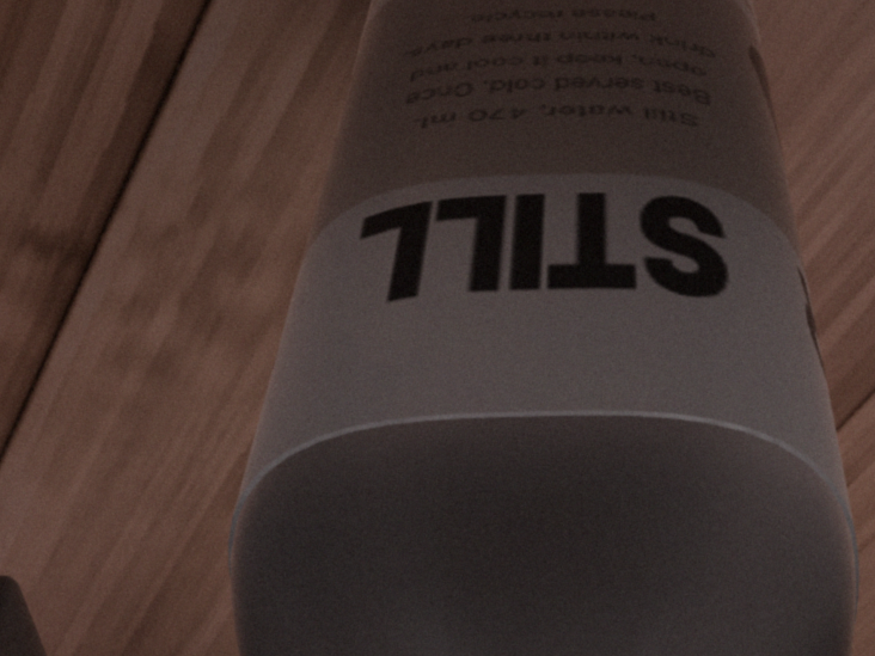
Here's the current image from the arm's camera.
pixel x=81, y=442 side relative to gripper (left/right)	Left.
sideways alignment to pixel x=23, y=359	Left by 11.9 cm.
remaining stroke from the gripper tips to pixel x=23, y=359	15.5 cm.
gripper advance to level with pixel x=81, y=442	15.5 cm.
